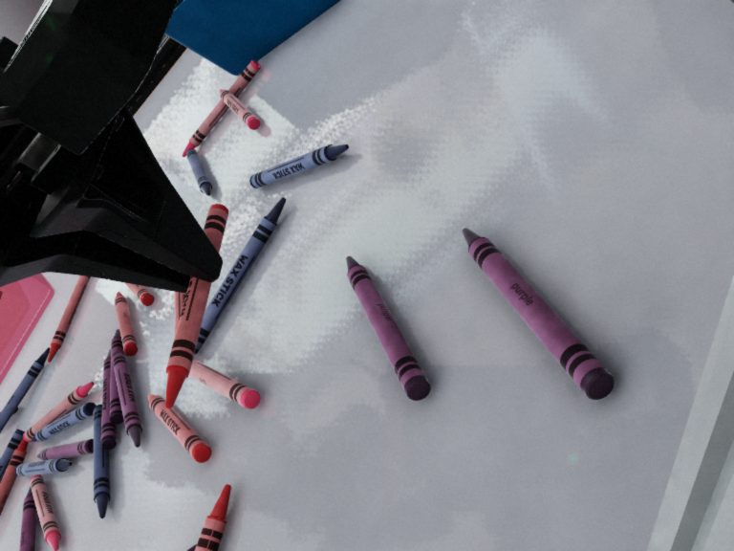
From the lens, the blue crayon seen at (46, 469) is about 49.2 cm away.
Along the camera's viewing axis, the red crayon seen at (189, 329) is 29.3 cm out.
Out of the pink crayon seen at (60, 411) and the point at (438, 545), closest to the camera is the point at (438, 545).
